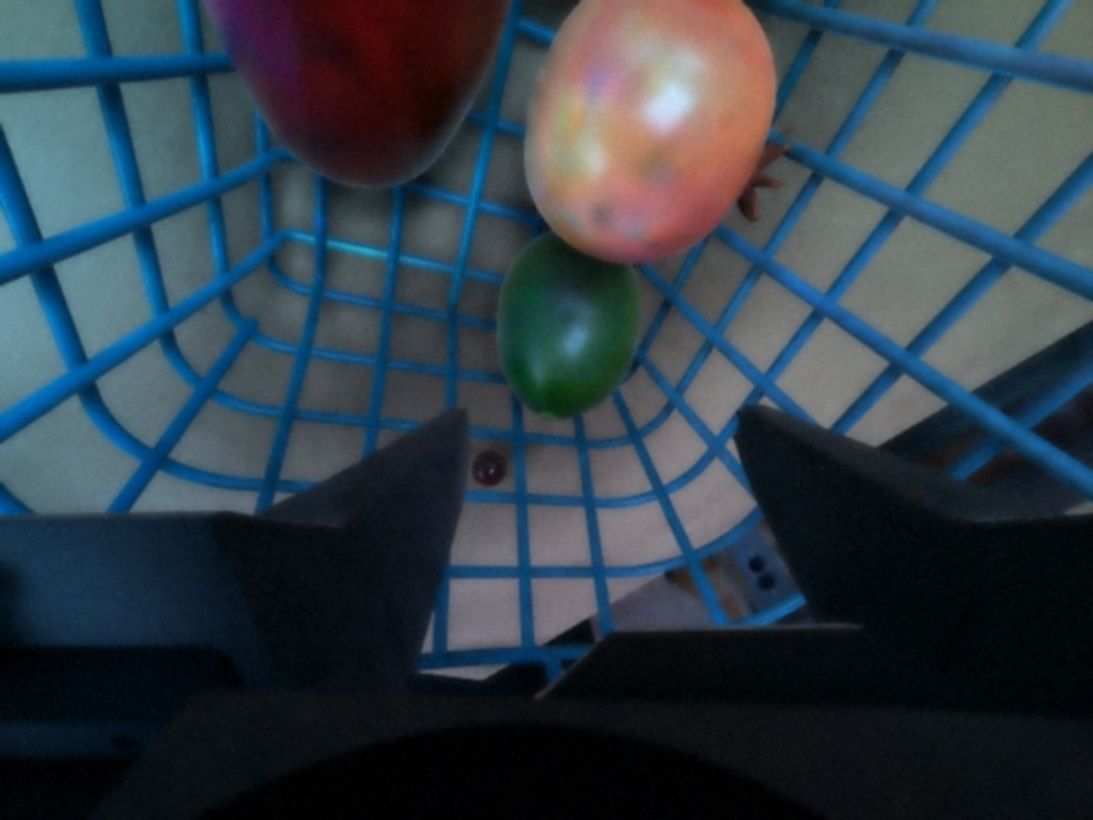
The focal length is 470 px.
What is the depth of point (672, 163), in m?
0.118
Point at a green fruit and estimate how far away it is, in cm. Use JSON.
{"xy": [559, 369], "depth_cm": 16.4}
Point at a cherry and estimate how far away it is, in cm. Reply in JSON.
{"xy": [494, 472], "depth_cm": 27.6}
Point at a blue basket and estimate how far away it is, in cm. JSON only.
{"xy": [1005, 58], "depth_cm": 10.1}
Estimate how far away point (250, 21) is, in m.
0.094
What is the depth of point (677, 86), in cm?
11.1
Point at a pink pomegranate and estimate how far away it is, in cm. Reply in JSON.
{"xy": [656, 152], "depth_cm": 11.7}
